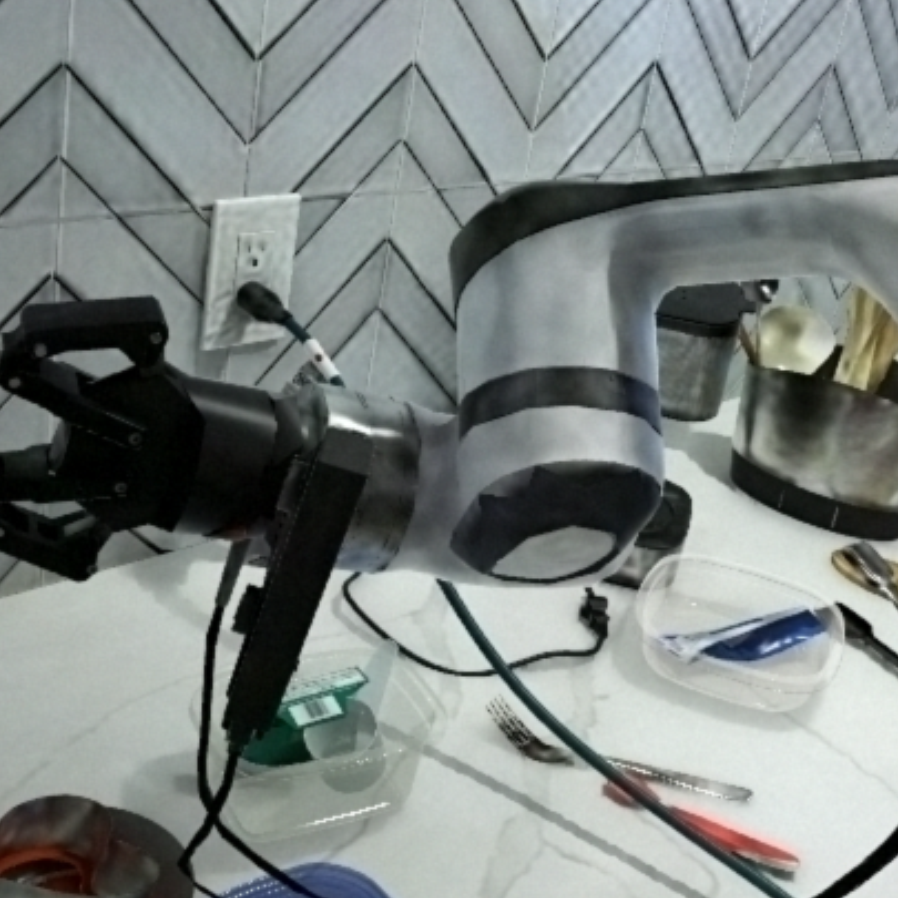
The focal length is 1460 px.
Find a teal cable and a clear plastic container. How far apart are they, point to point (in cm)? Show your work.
Teal cable: at (455, 599), depth: about 100.7 cm
Clear plastic container: at (701, 593), depth: about 127.0 cm
Offset across the image: about 19.6 cm
Depth offset = 127.0 - 100.7 = 26.3 cm
Straight-line distance = sqrt(offset across the image^2 + depth offset^2) = sqrt(19.6^2 + 26.3^2) = 32.8 cm
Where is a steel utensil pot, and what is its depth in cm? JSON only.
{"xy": [810, 475], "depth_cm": 143.4}
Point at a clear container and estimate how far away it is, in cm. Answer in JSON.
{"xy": [422, 728], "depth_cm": 96.1}
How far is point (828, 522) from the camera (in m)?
1.45
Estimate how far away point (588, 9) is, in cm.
127.8
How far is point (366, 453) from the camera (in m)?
0.62
